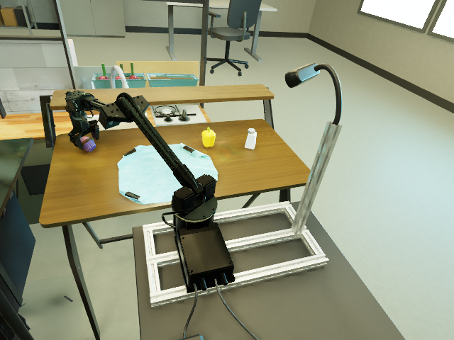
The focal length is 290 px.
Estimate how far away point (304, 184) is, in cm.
93.6
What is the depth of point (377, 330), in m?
0.550
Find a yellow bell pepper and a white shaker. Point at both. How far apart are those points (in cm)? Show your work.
Yellow bell pepper: at (208, 135), depth ≈ 101.1 cm
White shaker: at (252, 137), depth ≈ 103.8 cm
Gap in the image plane ≈ 15.6 cm
Depth gap = 103.8 - 101.1 = 2.7 cm
Straight-line distance = √(gap in the image plane² + depth gap²) = √(15.6² + 2.7²) = 15.8 cm
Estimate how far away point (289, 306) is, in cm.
57.1
